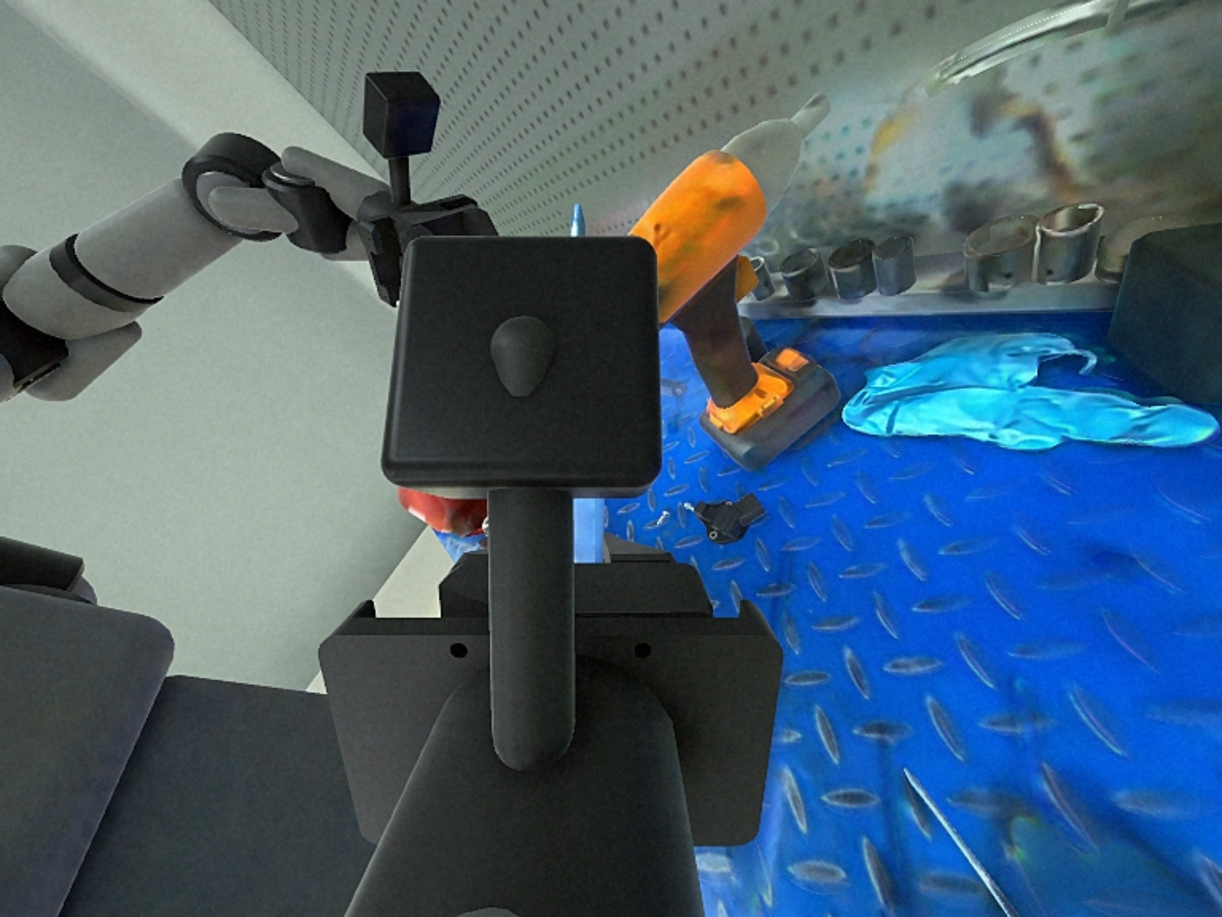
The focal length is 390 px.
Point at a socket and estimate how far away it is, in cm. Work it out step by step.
Pixel: (998, 260)
Edges: (1002, 218), (1002, 289)
Size in the image = 289 - 218 = 71 px
Physical size ~ 5.0 cm
Distance = focal length * physical size / size in the image = 390 * 5.0 / 71 = 27.5 cm
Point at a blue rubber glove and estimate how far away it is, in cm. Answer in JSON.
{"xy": [960, 373], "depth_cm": 29.5}
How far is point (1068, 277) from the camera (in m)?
0.264
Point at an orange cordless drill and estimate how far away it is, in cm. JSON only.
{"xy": [707, 204], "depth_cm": 22.4}
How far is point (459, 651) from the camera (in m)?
0.088
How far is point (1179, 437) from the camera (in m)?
0.218
